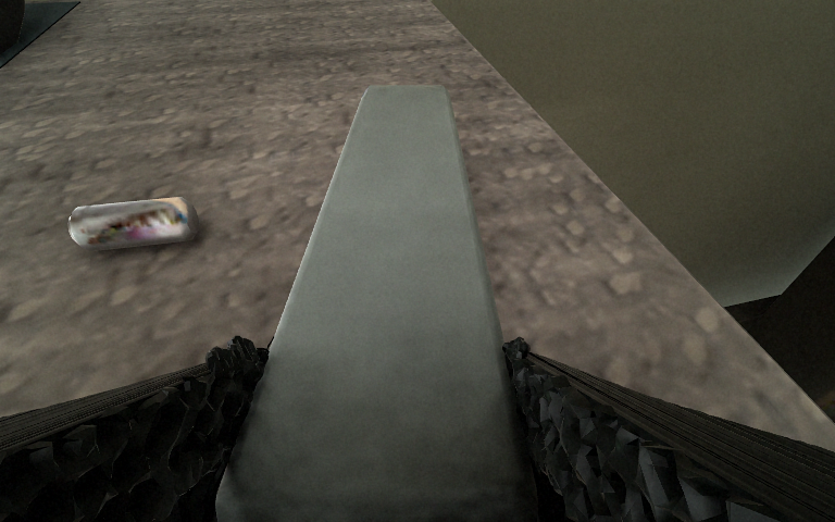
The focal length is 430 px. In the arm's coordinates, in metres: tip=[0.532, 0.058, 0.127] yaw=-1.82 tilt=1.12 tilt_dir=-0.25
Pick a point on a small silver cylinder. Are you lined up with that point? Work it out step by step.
Small silver cylinder: pixel (89, 235)
Spot straight below the gripper: (394, 457)
Gap right in the image ≈ -0.104 m
Gap up in the image ≈ 0.067 m
Image right, in the arm's axes = (cos(yaw), sin(yaw)) = (cos(-1.82), sin(-1.82)) = (-0.247, -0.969)
Image up, in the arm's axes = (-sin(yaw), cos(yaw)) = (0.969, -0.247)
Move = gap right × image right + gap up × image up = -0.104 × (-0.247, -0.969) + 0.067 × (0.969, -0.247) = (0.091, 0.084) m
Goal = tip + move = (0.532, 0.058) + (0.091, 0.084) = (0.623, 0.142) m
Distance to move = √(0.091² + 0.084²) = 0.124 m
Lined up (within 0.02 m)? 0.124 ≥ 0.02, so no
